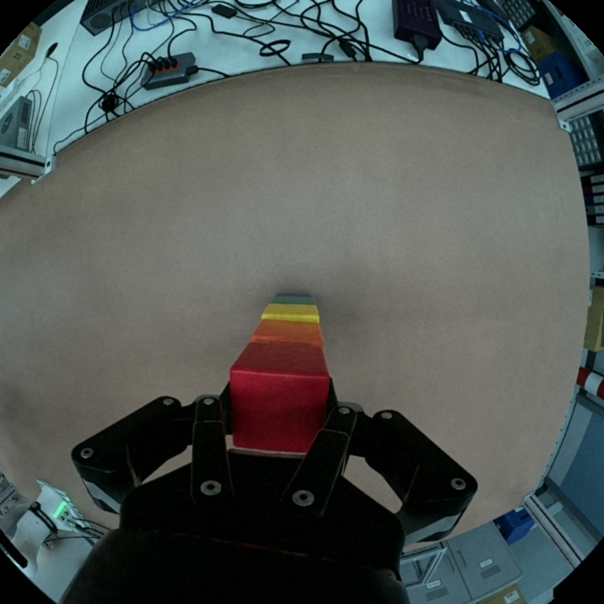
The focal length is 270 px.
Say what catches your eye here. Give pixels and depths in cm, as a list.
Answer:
- red block (285, 421): 12.5 cm
- yellow block (292, 311): 24.6 cm

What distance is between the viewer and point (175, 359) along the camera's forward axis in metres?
0.40

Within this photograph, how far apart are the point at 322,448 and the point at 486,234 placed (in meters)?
0.45

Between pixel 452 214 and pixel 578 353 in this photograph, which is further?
pixel 578 353

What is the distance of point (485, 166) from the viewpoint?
0.34 metres

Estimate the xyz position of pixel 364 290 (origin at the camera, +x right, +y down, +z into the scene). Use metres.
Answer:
(0.091, -0.017, 0.382)

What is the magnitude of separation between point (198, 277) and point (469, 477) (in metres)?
0.39

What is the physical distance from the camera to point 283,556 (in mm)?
27

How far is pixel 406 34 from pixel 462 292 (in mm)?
481

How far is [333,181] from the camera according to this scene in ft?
1.17

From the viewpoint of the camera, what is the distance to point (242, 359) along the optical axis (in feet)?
0.44

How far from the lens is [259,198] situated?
14.17 inches

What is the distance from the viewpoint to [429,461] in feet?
0.24

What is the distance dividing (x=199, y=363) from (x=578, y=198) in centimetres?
86.5

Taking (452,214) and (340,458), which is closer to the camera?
(340,458)

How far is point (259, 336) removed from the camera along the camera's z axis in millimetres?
180

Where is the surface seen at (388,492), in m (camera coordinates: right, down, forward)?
(0.185, 0.411, 0.456)
